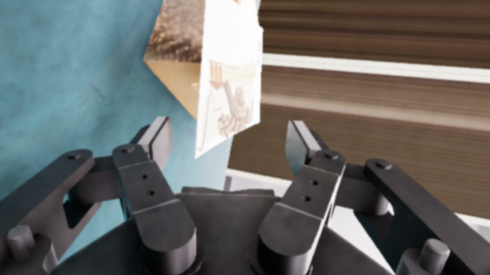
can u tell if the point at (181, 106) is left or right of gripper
left
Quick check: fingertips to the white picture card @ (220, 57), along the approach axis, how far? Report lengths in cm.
around 2.2 centimeters
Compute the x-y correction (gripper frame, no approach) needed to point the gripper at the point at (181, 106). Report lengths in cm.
left 4.6 centimeters; down 1.8 centimeters
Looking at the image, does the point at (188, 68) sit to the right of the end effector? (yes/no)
no
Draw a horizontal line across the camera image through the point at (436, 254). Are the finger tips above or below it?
above
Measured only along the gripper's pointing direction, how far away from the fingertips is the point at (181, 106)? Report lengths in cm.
around 9.9 centimeters
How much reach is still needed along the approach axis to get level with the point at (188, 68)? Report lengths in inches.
around 1.6 inches
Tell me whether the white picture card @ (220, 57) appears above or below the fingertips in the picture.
above
